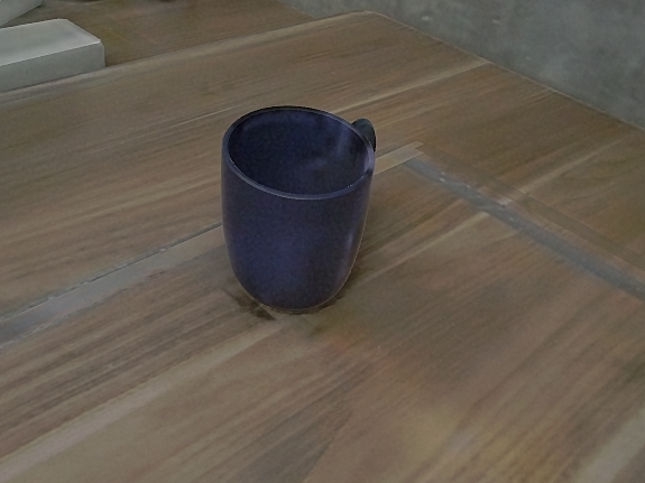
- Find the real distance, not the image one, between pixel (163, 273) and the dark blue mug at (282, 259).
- 88 mm
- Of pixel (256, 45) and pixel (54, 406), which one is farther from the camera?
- pixel (256, 45)
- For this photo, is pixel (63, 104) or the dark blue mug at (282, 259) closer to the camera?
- the dark blue mug at (282, 259)
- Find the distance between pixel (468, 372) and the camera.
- 394 mm
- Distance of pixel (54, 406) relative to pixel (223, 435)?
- 82 mm
